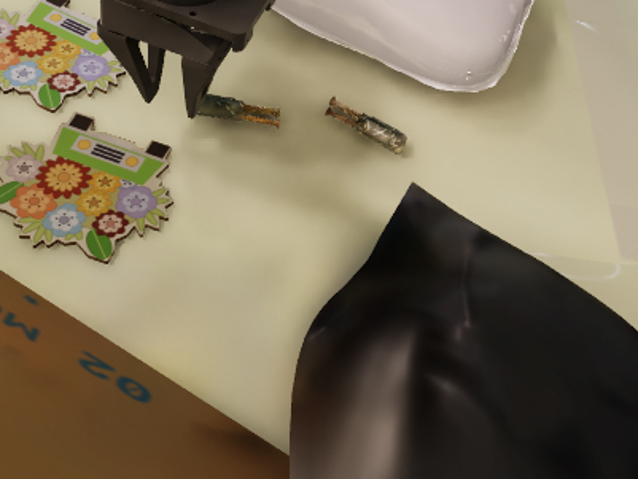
The distance between the lens and the green jeep cutout located at (91,190) is 59.4 centimeters.
Out of the spot at pixel (449,443) and the spot at pixel (288,223), the one further from the camera is the spot at pixel (288,223).
Comparing how far the spot at pixel (139,350) and the spot at pixel (16,379) are from the camera, the nearer is the spot at pixel (16,379).
